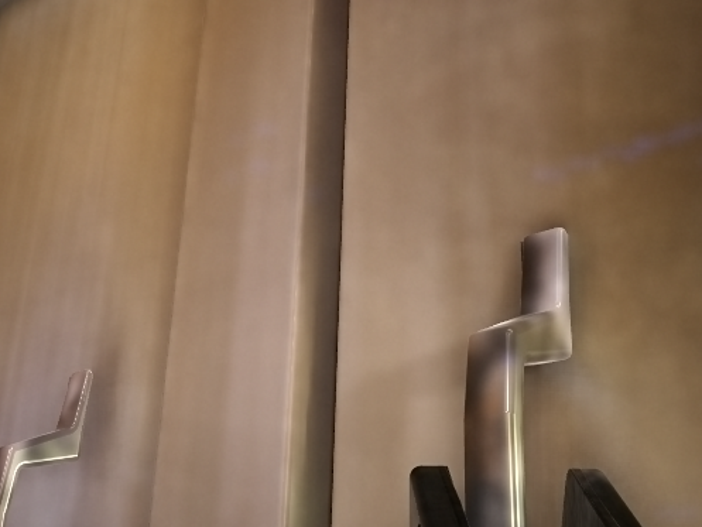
Depth reading at the spot at pixel (x=639, y=500)?
(A) 17.2 centimeters
(B) 37.1 centimeters
A

Distance from the spot at pixel (x=167, y=91) to the spot at pixel (x=521, y=336)?
(A) 44.3 centimeters
(B) 21.9 centimeters
B

Determine whether the spot at pixel (x=575, y=84) is positioned farther from the camera than the spot at pixel (x=377, y=173).
(A) Yes
(B) No
B

Need to know the nearer one: the spot at pixel (x=527, y=199) or the spot at pixel (x=521, y=336).
(A) the spot at pixel (x=521, y=336)
(B) the spot at pixel (x=527, y=199)
A

Depth estimate for the spot at pixel (x=167, y=91), please.
(A) 93.7 centimeters
(B) 35.3 centimeters
(C) 57.5 centimeters
B

How far away from the viewer does the spot at pixel (x=488, y=430) sit?
(A) 16.8 centimeters
(B) 10.7 centimeters
A

Between the spot at pixel (x=575, y=84) and the spot at pixel (x=488, y=430), what's the distance?
(A) 8.9 centimeters
(B) 4.8 centimeters
(C) 16.4 centimeters
(D) 30.4 centimeters
A

